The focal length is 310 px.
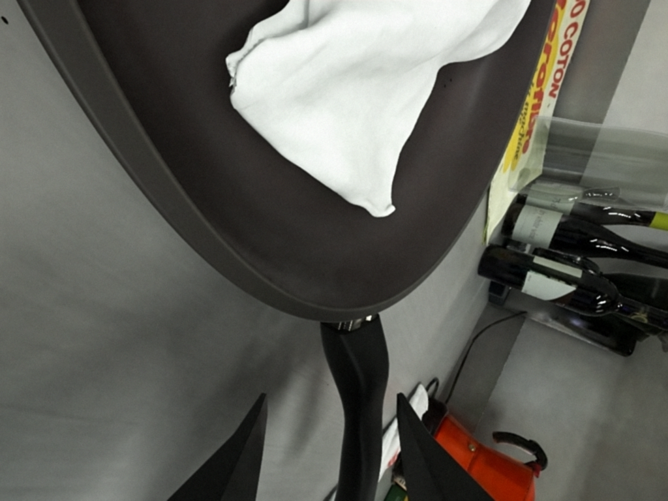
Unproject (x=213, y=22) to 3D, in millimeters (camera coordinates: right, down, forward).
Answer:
(-42, -80, 108)

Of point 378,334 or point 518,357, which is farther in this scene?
point 518,357

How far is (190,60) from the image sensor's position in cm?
10.7

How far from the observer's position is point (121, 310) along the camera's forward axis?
0.122 metres

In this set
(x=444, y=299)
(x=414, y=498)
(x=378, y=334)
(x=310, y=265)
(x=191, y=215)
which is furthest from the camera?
(x=444, y=299)

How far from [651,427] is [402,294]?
0.897 meters

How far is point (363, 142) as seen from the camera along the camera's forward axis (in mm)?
163

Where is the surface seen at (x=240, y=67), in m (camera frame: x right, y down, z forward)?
(-0.025, -0.048, 0.082)

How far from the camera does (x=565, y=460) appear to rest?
0.696 metres

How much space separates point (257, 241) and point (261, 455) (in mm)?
96

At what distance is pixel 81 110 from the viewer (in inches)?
3.67

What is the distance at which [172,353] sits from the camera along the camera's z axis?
146 mm

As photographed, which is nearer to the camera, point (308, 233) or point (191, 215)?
point (191, 215)

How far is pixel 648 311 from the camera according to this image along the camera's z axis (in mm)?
497

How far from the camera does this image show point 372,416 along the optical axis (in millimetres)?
176

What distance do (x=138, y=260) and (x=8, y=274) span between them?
1.39 inches

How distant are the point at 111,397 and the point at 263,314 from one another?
79mm

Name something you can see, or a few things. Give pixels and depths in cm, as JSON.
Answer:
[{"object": "large clear container", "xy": [594, 176], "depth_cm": 46.1}, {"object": "dark wine bottle", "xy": [509, 265], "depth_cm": 59.3}]
